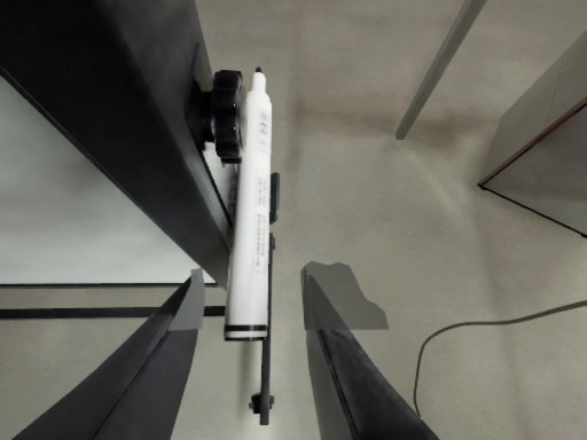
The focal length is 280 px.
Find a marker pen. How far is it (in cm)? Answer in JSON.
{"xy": [255, 269], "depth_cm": 10.4}
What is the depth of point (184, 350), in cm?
8.5
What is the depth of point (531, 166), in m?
0.926
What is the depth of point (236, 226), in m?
0.111
